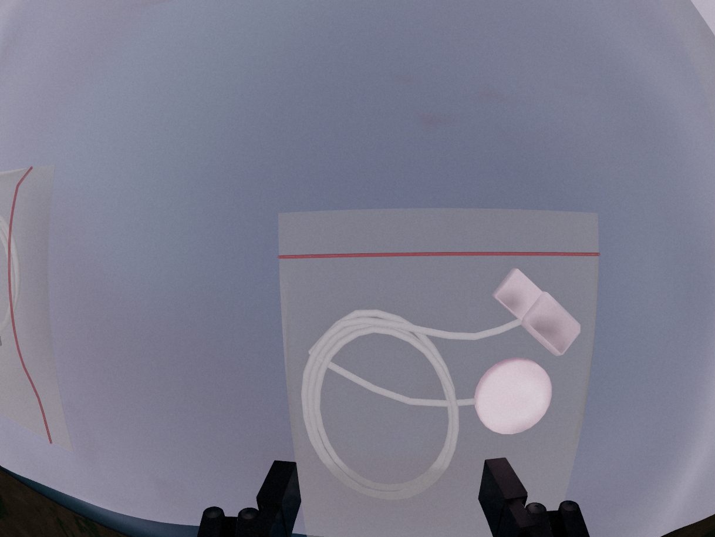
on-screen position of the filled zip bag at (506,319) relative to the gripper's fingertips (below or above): Above
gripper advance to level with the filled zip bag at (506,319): 0.014 m
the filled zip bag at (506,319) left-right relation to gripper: Right
